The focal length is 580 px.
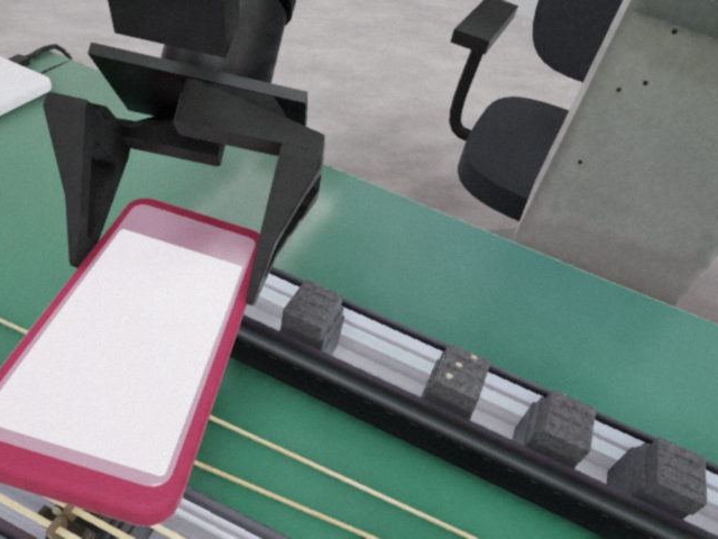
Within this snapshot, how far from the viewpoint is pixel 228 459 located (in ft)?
1.155

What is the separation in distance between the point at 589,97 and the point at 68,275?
1.526ft

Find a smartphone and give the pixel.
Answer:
(137, 432)

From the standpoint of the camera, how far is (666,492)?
32.5cm

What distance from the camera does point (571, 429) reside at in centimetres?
33.7

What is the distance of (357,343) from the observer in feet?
1.388

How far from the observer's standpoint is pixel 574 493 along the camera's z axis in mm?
346

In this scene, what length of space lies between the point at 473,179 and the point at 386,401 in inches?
34.12

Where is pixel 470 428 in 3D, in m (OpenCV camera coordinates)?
(0.067, 0.096, 0.349)

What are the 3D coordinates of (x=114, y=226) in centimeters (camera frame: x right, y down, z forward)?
(-13.0, -2.3, 30.7)

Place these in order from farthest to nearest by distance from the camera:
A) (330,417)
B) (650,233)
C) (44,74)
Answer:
(44,74), (650,233), (330,417)

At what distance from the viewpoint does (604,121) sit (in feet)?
1.752

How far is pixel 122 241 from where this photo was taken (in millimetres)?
298

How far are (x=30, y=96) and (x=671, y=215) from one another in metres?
0.639

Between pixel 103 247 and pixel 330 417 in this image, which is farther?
pixel 330 417

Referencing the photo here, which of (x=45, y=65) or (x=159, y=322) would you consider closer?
(x=159, y=322)

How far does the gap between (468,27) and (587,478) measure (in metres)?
0.956

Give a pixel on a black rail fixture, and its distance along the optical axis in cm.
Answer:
(500,408), 40.5 cm

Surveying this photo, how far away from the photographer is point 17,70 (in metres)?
0.595
